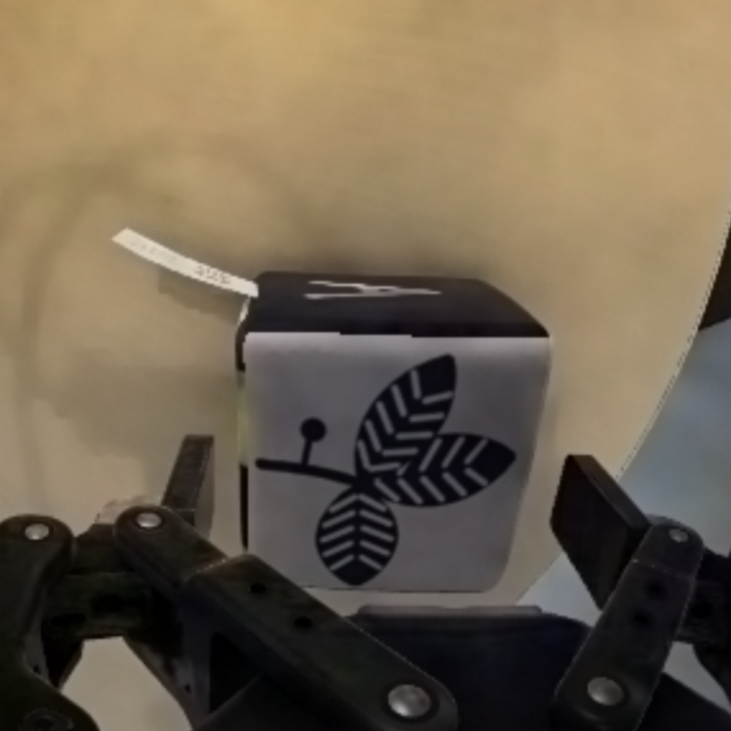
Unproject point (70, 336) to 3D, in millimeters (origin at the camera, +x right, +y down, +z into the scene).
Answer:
(-107, -12, 227)

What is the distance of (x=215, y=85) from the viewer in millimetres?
208

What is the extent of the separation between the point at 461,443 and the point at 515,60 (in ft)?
0.456

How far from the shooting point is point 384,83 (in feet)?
0.704

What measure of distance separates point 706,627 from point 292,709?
3.58 inches

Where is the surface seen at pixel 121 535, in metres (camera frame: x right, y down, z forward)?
(-0.040, 0.028, 0.102)

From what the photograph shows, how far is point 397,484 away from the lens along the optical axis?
0.557 feet

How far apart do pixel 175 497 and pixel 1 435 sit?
0.522ft

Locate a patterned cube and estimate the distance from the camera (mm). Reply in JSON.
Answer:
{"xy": [374, 382], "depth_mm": 161}

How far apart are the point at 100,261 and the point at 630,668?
207mm

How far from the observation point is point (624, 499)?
0.452 ft

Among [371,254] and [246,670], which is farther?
[371,254]

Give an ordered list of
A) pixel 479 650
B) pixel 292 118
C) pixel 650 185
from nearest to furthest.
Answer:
pixel 479 650 < pixel 292 118 < pixel 650 185

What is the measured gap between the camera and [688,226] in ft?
0.796

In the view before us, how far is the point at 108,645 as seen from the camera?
0.272m

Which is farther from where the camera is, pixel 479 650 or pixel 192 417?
pixel 192 417

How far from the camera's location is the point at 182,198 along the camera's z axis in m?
0.218

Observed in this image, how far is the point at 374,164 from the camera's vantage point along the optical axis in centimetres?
22.3
